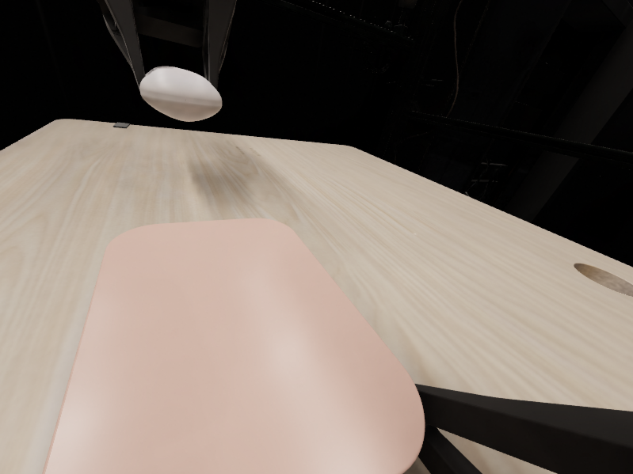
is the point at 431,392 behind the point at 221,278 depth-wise No.
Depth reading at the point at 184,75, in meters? 0.156m.
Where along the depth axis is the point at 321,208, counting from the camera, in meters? 0.262m.
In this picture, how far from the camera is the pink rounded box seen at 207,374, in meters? 0.062m.
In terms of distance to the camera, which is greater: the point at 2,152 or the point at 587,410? The point at 2,152.
